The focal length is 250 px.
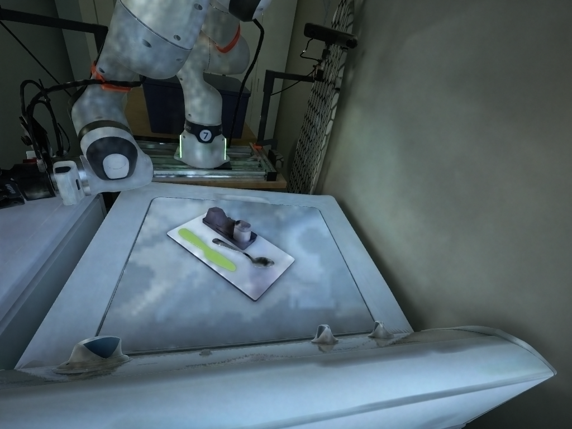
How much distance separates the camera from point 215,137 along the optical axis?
2.682ft

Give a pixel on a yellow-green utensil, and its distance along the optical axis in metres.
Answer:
[211,254], 0.559 metres

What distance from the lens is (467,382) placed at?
274 mm

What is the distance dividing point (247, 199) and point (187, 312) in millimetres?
427

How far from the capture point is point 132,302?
17.84 inches

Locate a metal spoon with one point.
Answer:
(261, 263)

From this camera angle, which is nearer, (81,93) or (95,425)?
(95,425)

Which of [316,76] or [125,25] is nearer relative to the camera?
[125,25]

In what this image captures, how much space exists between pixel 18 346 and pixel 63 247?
0.645 ft

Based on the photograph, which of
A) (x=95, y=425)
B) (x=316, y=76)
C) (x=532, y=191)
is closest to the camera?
(x=95, y=425)

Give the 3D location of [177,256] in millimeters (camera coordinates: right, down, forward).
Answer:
(-238, 93, 551)

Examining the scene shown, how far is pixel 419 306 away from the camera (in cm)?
60.4

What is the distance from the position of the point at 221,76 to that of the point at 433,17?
0.991 m

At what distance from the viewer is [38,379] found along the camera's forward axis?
0.236m

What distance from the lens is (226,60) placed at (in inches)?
26.77

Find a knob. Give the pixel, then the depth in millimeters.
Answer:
(95,346), 280 millimeters

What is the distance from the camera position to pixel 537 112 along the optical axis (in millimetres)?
400

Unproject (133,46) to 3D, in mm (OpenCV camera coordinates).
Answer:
(-223, -247, 368)

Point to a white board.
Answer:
(248, 279)

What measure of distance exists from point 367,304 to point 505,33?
1.906ft

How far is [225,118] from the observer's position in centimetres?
114.8
